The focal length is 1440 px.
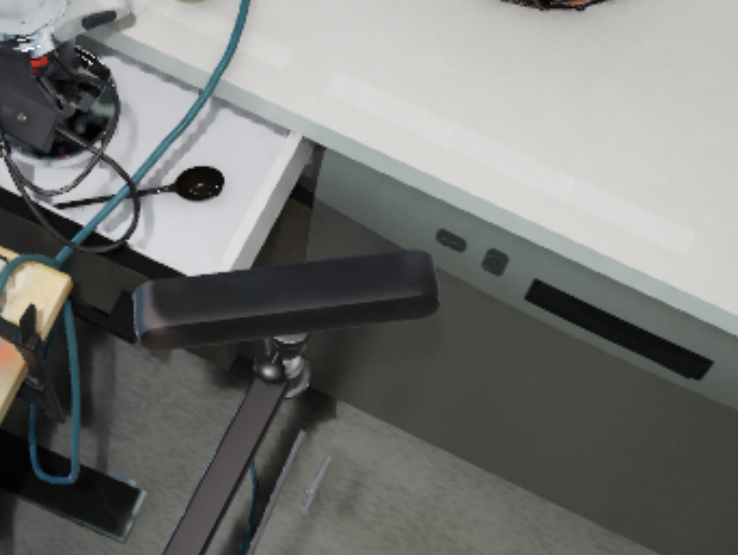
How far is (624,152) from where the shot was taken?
4.292ft

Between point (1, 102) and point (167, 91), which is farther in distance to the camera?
point (167, 91)

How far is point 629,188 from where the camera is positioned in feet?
4.251

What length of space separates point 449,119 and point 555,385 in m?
0.401

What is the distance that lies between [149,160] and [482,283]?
0.346m

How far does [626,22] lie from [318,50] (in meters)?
0.294

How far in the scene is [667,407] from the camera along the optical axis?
4.900 feet

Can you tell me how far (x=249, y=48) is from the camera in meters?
1.310

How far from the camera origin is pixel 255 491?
2.030 m

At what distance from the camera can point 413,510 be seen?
6.718 feet

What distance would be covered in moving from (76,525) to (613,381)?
859 millimetres

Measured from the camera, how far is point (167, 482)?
2.028 metres

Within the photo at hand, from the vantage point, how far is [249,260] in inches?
55.01

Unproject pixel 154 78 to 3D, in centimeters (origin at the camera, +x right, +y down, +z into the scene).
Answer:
(-22.3, -20.6, 147.8)

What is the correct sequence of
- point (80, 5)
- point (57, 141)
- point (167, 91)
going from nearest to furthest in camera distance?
1. point (80, 5)
2. point (57, 141)
3. point (167, 91)

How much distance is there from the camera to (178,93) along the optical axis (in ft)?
4.836

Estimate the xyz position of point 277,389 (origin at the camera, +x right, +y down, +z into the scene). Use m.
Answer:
(-0.058, 0.071, 0.908)

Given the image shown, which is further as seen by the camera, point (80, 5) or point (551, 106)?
point (551, 106)

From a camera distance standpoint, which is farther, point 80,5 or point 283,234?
point 283,234

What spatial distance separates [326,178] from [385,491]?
2.579ft

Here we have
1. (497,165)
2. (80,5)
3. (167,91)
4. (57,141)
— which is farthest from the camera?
(167,91)

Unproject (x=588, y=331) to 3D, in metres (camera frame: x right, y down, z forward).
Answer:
(0.208, 0.051, 1.377)

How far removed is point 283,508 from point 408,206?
79.9 cm
